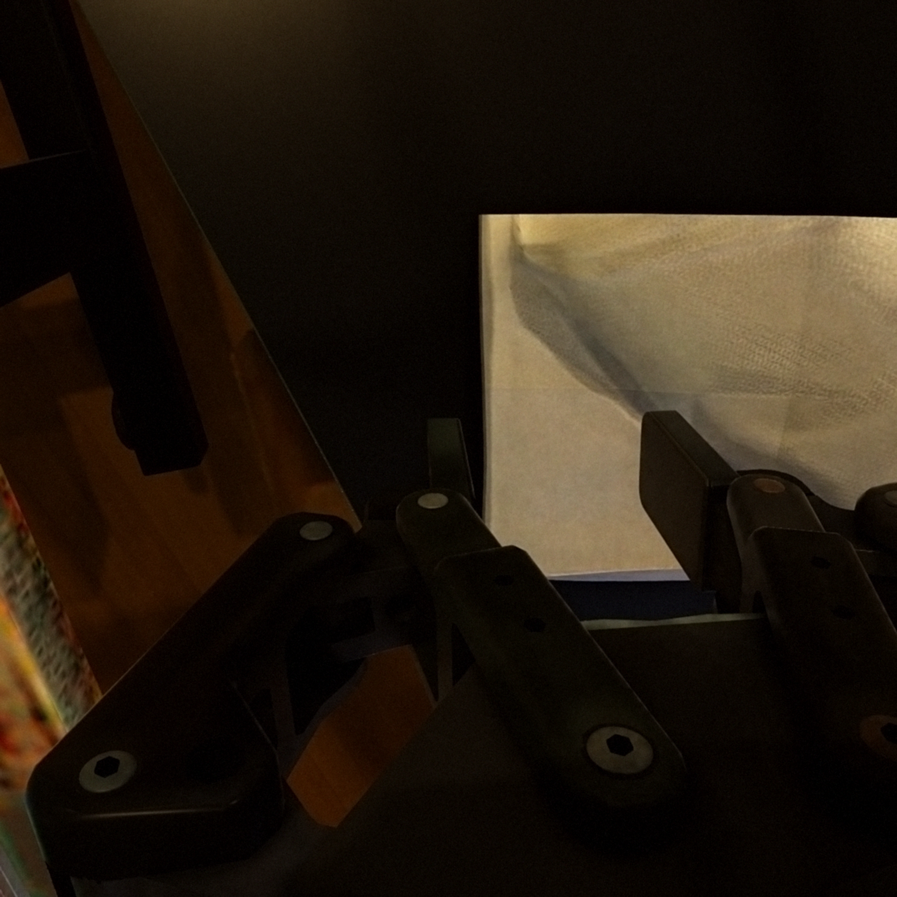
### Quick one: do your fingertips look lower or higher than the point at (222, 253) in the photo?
lower

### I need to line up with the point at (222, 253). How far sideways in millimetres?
80 left

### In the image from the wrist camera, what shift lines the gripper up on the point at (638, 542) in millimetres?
44 right, then 63 down

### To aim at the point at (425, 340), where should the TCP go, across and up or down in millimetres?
24 left, then 4 up

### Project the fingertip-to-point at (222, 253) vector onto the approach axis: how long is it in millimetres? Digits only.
71

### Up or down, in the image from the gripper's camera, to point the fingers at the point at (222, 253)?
up

